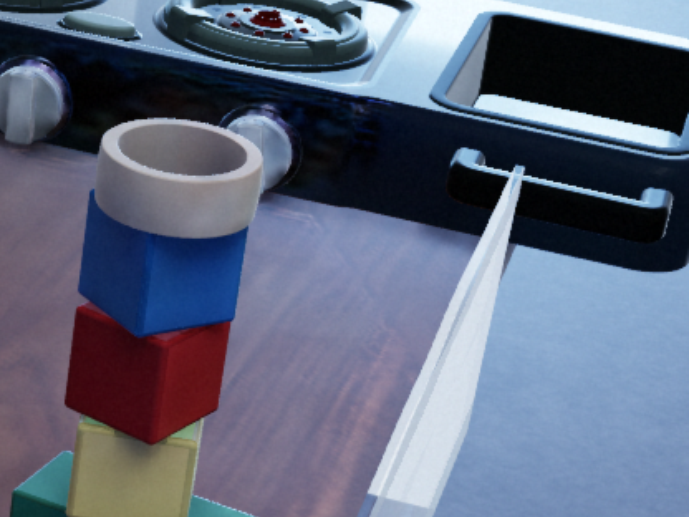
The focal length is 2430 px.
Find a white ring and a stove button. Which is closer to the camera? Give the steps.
White ring: at (214, 169), depth: about 61.3 cm
Stove button: at (96, 27), depth: about 95.6 cm
Compare the depths: 61.3 < 95.6
Closer to the camera: white ring
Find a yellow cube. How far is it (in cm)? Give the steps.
Position in the image: (103, 469)
Endpoints: (72, 459), (195, 478)
Apparent size = sqrt((195 - 72)^2 + (478 - 459)^2) = 124 px
Physical size: about 3.2 cm
Depth = focal length * physical size / apparent size = 2430 * 3.2 / 124 = 62.7 cm
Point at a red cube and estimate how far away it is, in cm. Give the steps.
Position in the image: (171, 380)
Endpoints: (69, 366), (221, 388)
Apparent size = sqrt((221 - 69)^2 + (388 - 366)^2) = 154 px
Physical size: about 4.1 cm
Depth = focal length * physical size / apparent size = 2430 * 4.1 / 154 = 64.7 cm
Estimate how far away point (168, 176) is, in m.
0.580
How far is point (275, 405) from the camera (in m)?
0.783
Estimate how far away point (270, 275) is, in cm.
87.5
